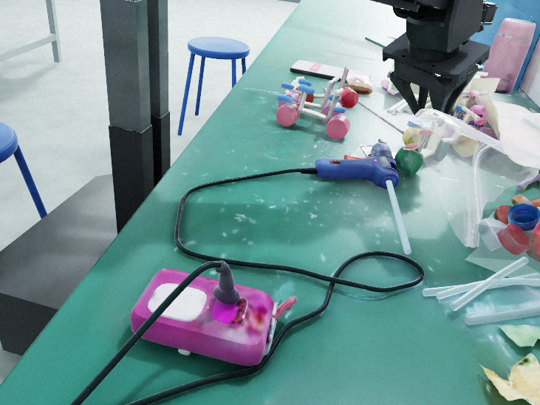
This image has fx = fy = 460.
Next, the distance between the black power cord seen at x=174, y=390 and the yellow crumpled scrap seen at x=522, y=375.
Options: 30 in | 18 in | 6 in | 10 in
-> 10 in
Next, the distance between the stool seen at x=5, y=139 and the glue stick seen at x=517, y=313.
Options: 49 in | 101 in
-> 49 in
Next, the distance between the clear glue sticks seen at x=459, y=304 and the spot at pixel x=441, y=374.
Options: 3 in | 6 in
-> 3 in
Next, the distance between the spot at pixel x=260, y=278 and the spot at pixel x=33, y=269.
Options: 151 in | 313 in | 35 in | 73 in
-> 35 in
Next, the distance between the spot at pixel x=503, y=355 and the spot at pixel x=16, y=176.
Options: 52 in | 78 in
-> 78 in
